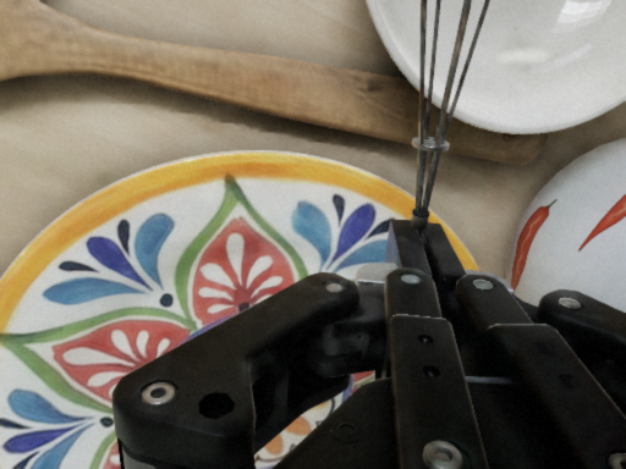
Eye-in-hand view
### what depth is the wooden spoon at pixel 269,82 at
[A] 0.36 m [B] 0.22 m [C] 0.60 m
[B] 0.22 m

### Judging from the image, how far is the metal whisk at pixel 429,145 from the wooden spoon at pixel 269,82?
[A] 0.09 m [B] 0.31 m [C] 0.56 m [D] 0.17 m
[A] 0.09 m

### How far does pixel 117,170 lie from the point of view of this shot?
[A] 0.42 m [B] 0.23 m
[B] 0.23 m

### Which is further into the scene, pixel 476,200 or the metal whisk at pixel 429,145?
[A] the metal whisk at pixel 429,145 [B] pixel 476,200
[B] pixel 476,200

### Am I right that pixel 29,23 is closer to the camera than pixel 199,370, or not?
[A] Yes [B] No
[B] No

### Which is nearer to the camera, would you say: pixel 417,301 or pixel 532,226?
[A] pixel 532,226 [B] pixel 417,301
[B] pixel 417,301

### Camera-to-pixel 93,69 range?
[A] 0.20 m [B] 0.14 m
[A] 0.20 m

### Distance between pixel 476,200 and pixel 532,226 please
[A] 0.04 m [B] 0.03 m
[B] 0.03 m

